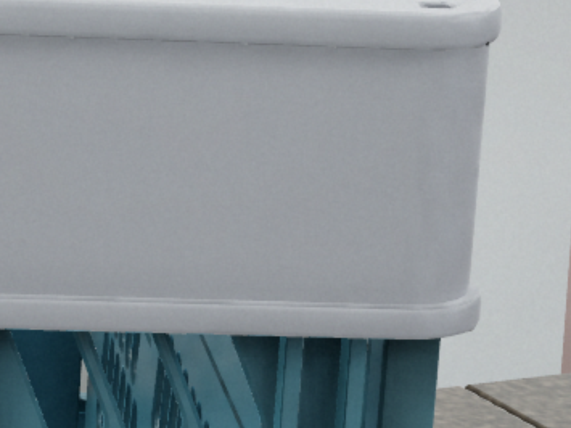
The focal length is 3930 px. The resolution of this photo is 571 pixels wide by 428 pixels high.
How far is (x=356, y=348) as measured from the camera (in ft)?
1.429

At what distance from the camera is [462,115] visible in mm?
430

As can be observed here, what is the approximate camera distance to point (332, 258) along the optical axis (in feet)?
1.411

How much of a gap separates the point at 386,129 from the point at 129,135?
2.8cm

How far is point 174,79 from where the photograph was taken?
0.422 metres

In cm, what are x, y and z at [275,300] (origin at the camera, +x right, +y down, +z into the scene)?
(-0.1, 0.9, 43.0)

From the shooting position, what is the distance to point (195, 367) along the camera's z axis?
0.591 meters

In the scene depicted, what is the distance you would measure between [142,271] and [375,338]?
0.027 meters

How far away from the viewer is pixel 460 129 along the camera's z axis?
43.0 centimetres

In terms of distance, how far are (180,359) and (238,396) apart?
6.0 cm

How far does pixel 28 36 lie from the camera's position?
419 mm

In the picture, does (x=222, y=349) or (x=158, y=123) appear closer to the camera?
(x=158, y=123)

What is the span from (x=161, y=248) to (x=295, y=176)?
1.6cm

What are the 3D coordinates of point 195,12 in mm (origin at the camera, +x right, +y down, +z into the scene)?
(-10, -22, 419)

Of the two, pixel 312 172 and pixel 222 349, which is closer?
pixel 312 172

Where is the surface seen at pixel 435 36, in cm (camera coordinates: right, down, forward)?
(1.6, -1.9, 42.4)

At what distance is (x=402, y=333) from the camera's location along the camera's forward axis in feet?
1.418

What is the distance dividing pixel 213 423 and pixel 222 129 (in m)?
0.152

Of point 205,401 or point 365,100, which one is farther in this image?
point 205,401

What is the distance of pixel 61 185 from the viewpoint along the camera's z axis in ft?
1.389
